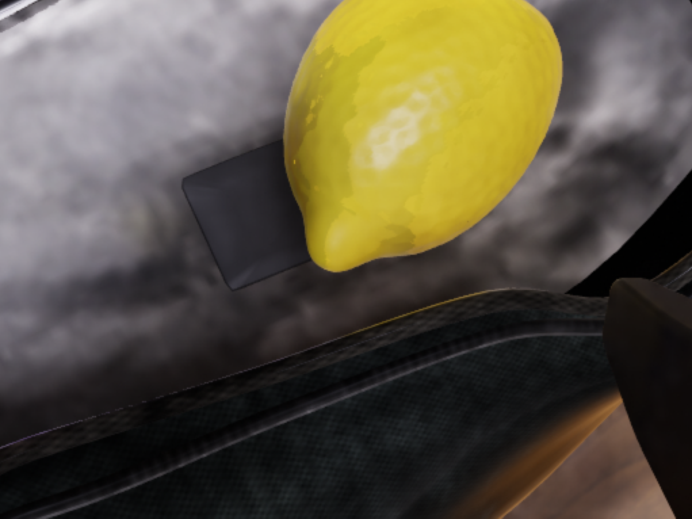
How far does the yellow lemon lie from the point of view of this shot? -> 177 millimetres
How far up or down in the gripper frame must the TCP shift to be aligned with the yellow lemon? -> Up 5 millimetres
